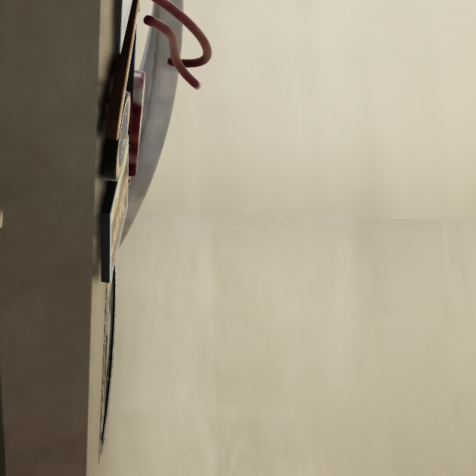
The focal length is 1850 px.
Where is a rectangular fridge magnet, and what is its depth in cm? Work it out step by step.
Pixel: (111, 236)
Edges: (100, 270), (128, 145)
Apparent span = √((128 - 100)² + (270 - 145)²) = 128 px
Real span ≈ 9.0 cm
Distance from the camera = focal length · real span / apparent span = 1850 · 9.0 / 128 = 130.1 cm
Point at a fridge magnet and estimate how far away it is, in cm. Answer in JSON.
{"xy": [168, 4], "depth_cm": 131.3}
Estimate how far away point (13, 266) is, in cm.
124.4
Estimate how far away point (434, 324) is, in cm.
284.0
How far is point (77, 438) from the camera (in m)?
1.460
